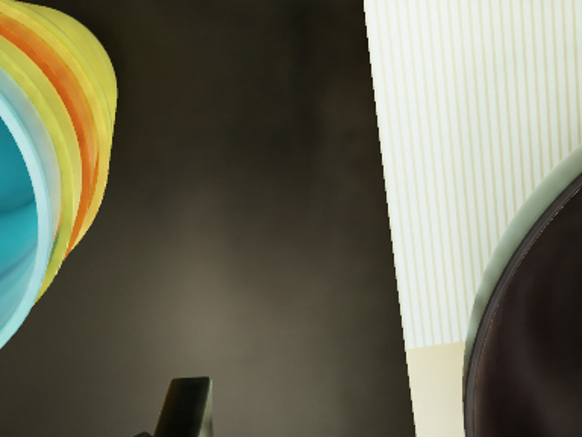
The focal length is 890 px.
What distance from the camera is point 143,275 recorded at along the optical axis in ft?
1.063

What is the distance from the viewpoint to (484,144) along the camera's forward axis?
27.0 cm

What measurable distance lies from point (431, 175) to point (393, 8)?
0.052 m

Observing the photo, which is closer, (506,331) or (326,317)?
(506,331)

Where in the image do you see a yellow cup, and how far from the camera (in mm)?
(38, 81), 188 mm

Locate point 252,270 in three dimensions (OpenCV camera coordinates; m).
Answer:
(-0.014, 0.019, 0.324)

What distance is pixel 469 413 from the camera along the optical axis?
227 mm

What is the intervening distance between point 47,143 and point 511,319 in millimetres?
158

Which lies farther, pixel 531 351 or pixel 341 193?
pixel 341 193

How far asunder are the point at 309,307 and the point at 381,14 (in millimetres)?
118

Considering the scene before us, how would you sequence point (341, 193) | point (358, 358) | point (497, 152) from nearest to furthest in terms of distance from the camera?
point (497, 152)
point (341, 193)
point (358, 358)

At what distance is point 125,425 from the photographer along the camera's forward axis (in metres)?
0.344

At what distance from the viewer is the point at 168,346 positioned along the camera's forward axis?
33.3 centimetres

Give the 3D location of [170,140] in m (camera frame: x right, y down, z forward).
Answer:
(-0.042, -0.027, 0.308)

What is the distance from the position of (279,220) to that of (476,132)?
0.269 ft

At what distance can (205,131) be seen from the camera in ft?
1.007

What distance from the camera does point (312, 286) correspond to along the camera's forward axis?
32.6 centimetres

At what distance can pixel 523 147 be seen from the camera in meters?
0.271
